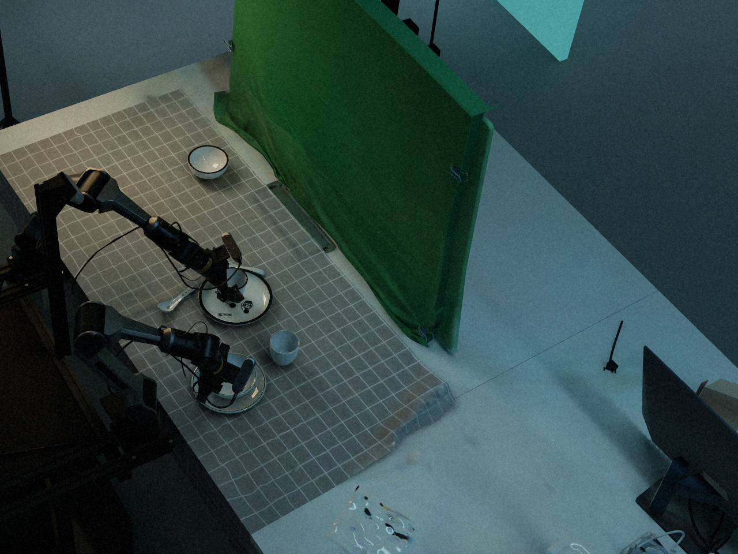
Is it the white bowl seen at x=215, y=164 or pixel x=494, y=456 that's farther from the camera? Answer in a sentence.
I'd go with the white bowl seen at x=215, y=164.
how far away is the green backdrop cloth seen at x=312, y=100 from the camera in this shot
A rough figure will do. Tell me briefly.
Around 3.2 metres.
Estimate the distance between the camera and the clear plastic bag seen at x=385, y=528. A rough figure will do. Tell me briefly.
About 2.9 metres.
For this image, determine the depth of the cup seen at x=281, y=342. A rough figure will do. Tell me briefly.
3.2 metres or so.
Taking depth into account, what's the distance between the green backdrop cloth seen at x=312, y=100 and the clear plastic bag seen at x=385, y=528? A rough figure will do. Tell me briefly.
Close to 1.1 metres.
Tell me the depth offset from pixel x=92, y=202 to pixel x=36, y=149. A rough figure will do. Tell me briefly.
By about 0.6 metres.
Which has the larger depth value, pixel x=272, y=326 or pixel x=655, y=273? Tell me briefly.
Probably pixel x=655, y=273.
What's the camera depth reading for pixel x=485, y=453? A rough figure will do. Answer in a sentence.
I'd estimate 3.0 metres.
